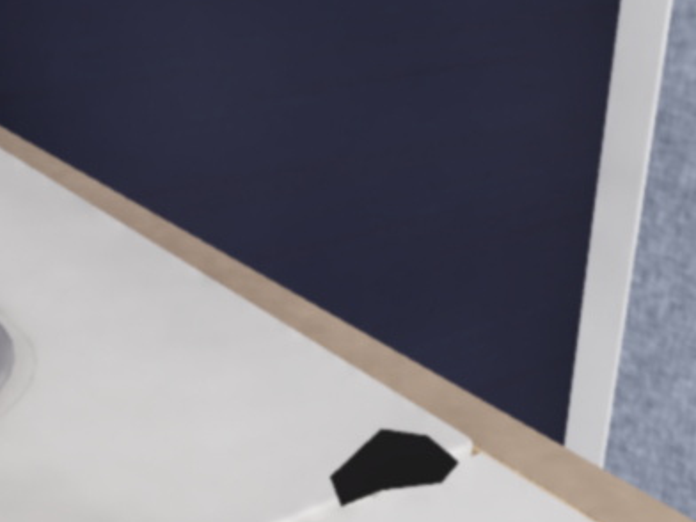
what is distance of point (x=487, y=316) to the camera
86.8 centimeters

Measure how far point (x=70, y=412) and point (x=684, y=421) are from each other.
79.0 centimeters

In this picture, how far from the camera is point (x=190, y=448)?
18.5 centimeters

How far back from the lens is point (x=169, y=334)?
23.0 centimeters

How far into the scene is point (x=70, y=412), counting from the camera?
19.5 centimeters

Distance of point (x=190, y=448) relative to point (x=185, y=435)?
0.5 centimeters

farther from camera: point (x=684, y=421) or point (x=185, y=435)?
point (x=684, y=421)

